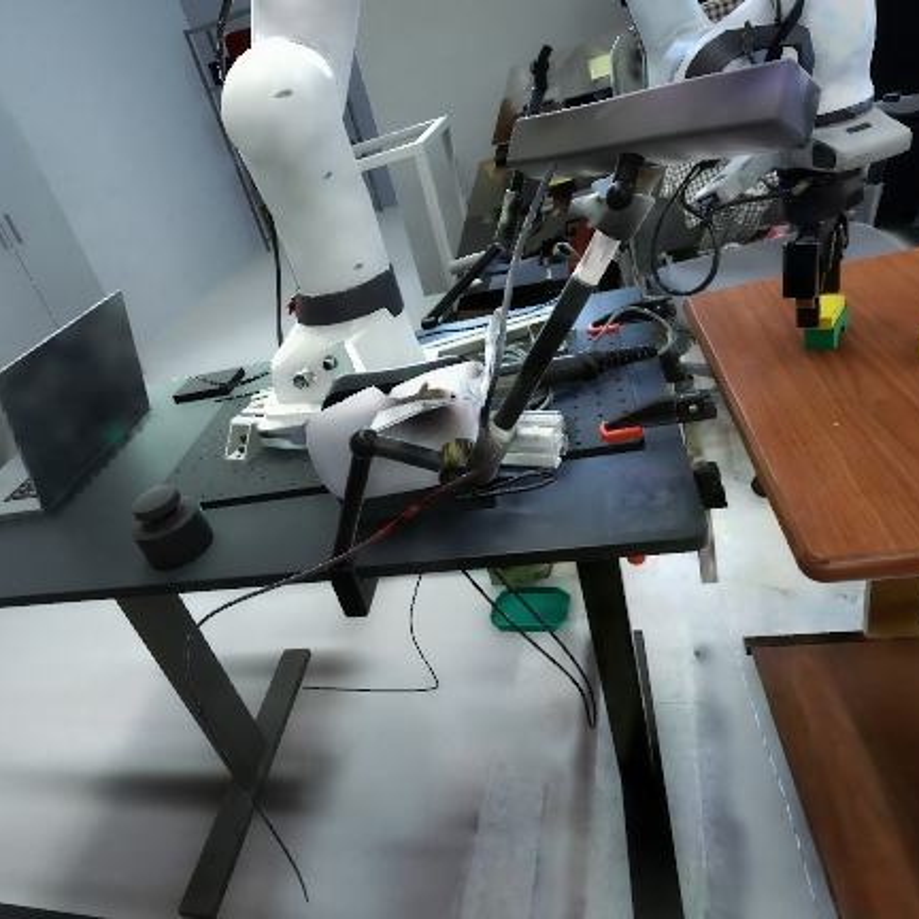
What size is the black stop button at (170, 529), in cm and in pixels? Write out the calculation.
Physical size ≈ 9.3 cm
Opposite edges: (149, 490), (189, 563)
Apparent size = √((189 - 149)² + (563 - 490)²) = 83 px
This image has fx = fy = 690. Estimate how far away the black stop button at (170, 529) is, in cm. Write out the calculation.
Depth = focal length × physical size / apparent size = 690 × 9.3 / 83 = 77.3 cm
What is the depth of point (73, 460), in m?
1.033
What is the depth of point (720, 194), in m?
0.722
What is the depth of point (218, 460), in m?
0.948
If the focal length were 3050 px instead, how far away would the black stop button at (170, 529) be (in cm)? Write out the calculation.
Depth = focal length × physical size / apparent size = 3050 × 9.3 / 83 = 341.7 cm
